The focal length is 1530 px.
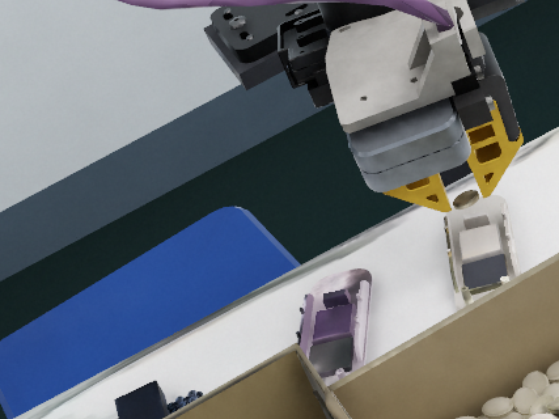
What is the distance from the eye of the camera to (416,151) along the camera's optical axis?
57.5cm

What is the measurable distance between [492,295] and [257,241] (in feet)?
2.72

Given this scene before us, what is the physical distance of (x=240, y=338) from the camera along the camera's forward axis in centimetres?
72.6

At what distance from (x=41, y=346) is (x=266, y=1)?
92.9 centimetres

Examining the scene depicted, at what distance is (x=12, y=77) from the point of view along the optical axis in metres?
2.29

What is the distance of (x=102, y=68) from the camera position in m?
2.33

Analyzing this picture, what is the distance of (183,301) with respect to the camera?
4.527 feet

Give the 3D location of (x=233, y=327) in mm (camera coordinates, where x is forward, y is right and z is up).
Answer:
(734, -22, -57)

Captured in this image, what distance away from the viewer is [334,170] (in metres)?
2.31

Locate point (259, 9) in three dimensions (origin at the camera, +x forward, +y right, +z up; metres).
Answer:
(0.942, -0.012, 0.123)

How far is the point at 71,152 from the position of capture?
7.807ft

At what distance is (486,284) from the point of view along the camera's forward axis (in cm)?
67.8

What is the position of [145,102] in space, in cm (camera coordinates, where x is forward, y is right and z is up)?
(238.1, -20.8, 16.6)

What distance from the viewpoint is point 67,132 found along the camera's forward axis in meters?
2.36

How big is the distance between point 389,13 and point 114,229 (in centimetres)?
182.9
